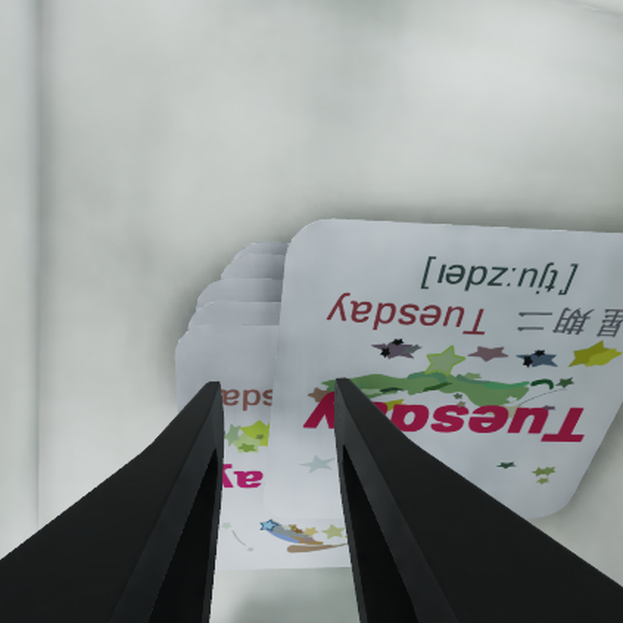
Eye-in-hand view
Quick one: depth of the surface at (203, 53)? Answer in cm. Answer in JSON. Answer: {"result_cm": 10.0}
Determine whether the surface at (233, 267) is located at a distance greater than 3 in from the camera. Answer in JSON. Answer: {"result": true}
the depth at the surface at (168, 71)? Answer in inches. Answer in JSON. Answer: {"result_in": 4.0}
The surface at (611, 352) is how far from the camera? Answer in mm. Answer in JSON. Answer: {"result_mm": 139}
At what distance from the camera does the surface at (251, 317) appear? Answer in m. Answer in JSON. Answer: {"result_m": 0.125}
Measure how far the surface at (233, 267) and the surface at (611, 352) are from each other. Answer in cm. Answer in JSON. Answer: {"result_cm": 10.1}
